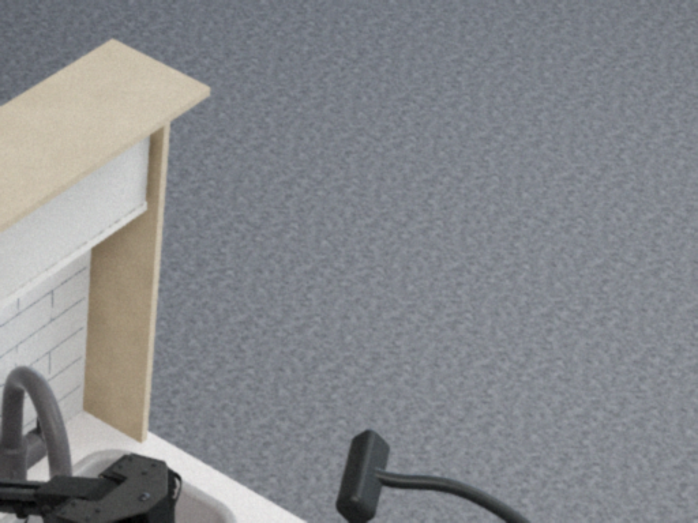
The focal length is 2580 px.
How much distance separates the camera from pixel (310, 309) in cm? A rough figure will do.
377

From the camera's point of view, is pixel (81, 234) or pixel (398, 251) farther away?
pixel (398, 251)

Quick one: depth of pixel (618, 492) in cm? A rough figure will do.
352

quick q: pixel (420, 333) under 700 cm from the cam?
yes

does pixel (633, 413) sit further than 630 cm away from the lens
no

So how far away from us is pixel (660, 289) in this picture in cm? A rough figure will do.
390

